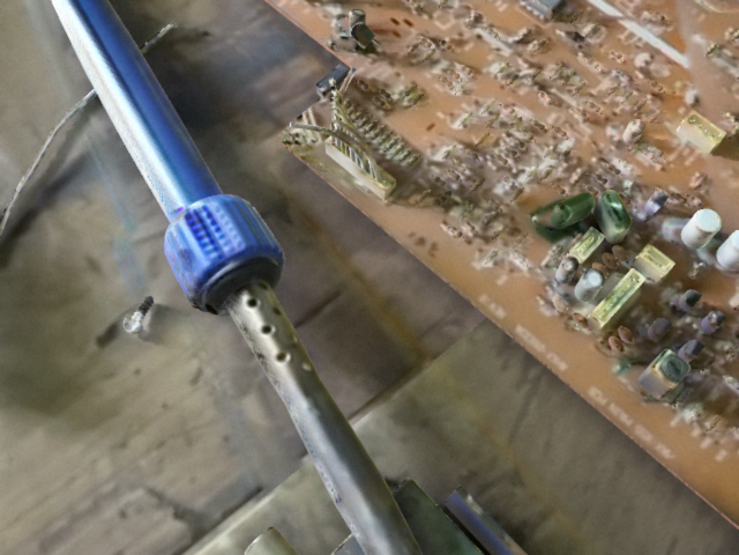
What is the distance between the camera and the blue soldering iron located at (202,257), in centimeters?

19.4 centimeters.

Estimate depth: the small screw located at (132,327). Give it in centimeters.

21.4 centimeters.

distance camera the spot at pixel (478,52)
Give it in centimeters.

24.4 centimeters.

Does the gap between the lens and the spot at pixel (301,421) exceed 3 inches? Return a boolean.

True

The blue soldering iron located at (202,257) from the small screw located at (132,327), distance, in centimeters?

3.4 centimeters.

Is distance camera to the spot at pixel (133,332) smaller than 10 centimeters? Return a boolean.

False

